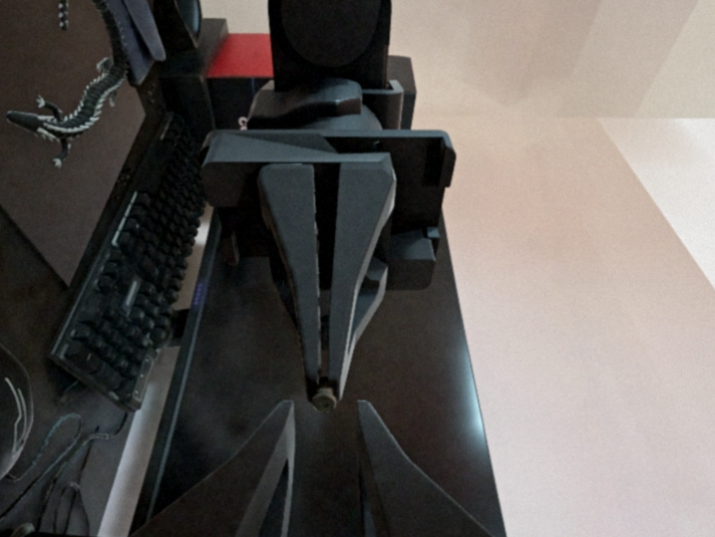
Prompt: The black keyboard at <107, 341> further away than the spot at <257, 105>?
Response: yep

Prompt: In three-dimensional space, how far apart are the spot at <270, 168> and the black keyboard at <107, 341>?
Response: 39.0 cm

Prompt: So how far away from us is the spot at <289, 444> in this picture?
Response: 10.9 cm

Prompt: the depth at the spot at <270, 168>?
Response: 15.8 cm

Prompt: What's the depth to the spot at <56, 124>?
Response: 38.9 cm

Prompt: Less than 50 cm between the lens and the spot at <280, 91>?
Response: yep

